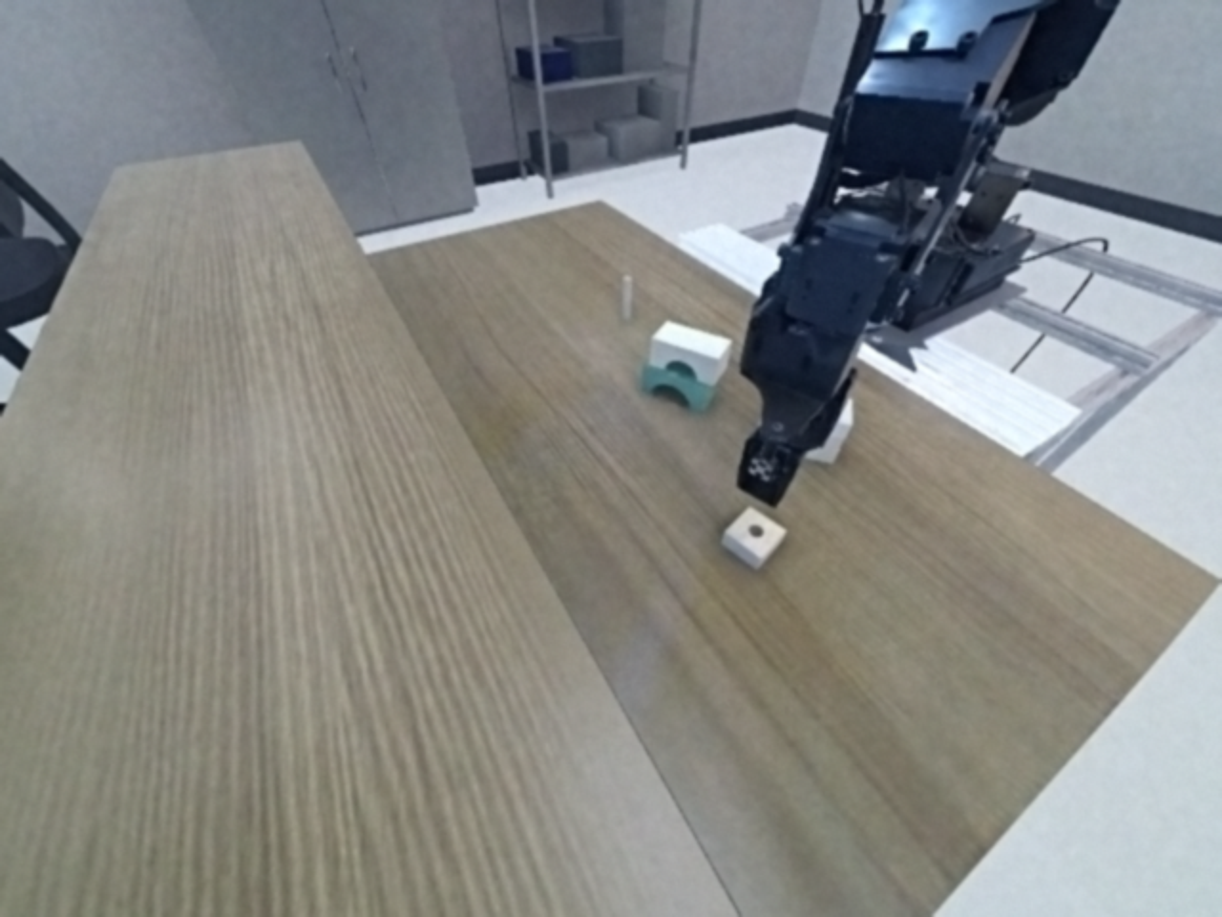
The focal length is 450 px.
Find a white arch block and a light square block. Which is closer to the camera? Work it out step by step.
White arch block: at (692, 341), depth ≈ 37.5 cm
Light square block: at (739, 539), depth ≈ 29.8 cm
Comparison: 29.8 < 37.5
Closer to the camera: light square block
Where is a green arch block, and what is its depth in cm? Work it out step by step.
Pixel: (673, 373)
Endpoints: (642, 368), (714, 396)
Apparent size = √((714 − 642)² + (396 − 368)²) = 77 px
Physical size ≈ 6.9 cm
Distance = focal length × physical size / apparent size = 450 × 6.9 / 77 = 40.3 cm
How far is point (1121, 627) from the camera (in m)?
0.272
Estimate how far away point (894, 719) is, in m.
0.241
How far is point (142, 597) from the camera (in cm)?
14.9
